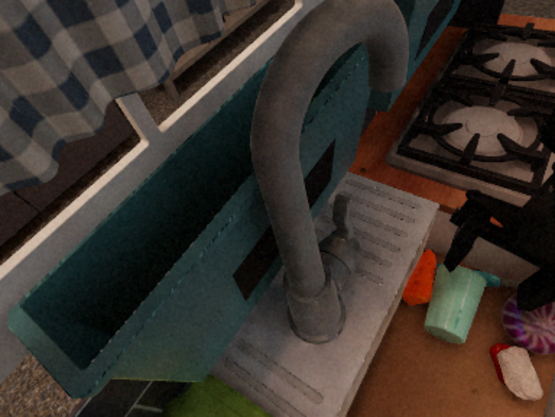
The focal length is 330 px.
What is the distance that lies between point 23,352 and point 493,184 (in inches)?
14.60

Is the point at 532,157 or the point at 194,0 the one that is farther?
the point at 532,157

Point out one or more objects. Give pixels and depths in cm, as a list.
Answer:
- mint green cup [457,294]: 31.7 cm
- tap lever [341,251]: 25.2 cm
- tap spout [284,89]: 11.0 cm

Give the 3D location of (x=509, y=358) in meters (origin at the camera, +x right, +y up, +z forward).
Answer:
(0.208, -0.134, 0.291)

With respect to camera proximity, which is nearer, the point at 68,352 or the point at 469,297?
the point at 68,352

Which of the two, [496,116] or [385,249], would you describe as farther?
[496,116]

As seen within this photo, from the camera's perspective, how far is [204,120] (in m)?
0.18

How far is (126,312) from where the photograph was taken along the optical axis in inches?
7.19

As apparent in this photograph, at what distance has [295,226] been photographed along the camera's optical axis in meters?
0.16

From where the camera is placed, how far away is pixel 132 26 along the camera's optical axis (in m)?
0.12

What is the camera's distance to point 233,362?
0.904 ft

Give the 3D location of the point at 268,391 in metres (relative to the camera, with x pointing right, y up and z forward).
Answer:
(-0.007, -0.142, 0.258)

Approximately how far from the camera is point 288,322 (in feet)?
0.94

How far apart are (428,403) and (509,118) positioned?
30.6cm

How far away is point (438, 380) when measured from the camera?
319mm

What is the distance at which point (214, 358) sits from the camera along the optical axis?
0.736ft

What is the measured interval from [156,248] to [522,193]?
1.054ft

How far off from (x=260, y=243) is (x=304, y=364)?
0.13 meters
